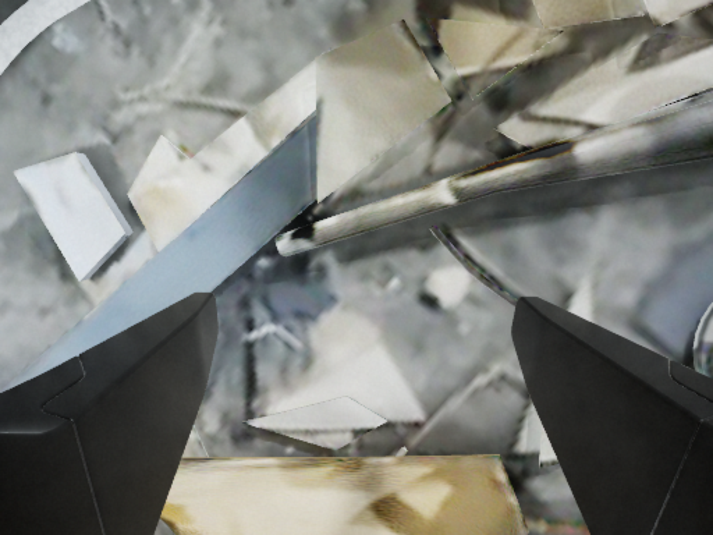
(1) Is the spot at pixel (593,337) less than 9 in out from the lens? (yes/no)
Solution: yes
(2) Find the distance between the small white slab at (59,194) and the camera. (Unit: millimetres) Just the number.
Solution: 167
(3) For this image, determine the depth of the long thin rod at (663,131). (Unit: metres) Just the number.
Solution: 0.149
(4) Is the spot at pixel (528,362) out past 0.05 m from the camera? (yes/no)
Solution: yes
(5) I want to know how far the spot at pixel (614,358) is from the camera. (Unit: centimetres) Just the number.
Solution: 7.9
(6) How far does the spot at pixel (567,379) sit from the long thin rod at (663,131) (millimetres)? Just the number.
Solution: 100
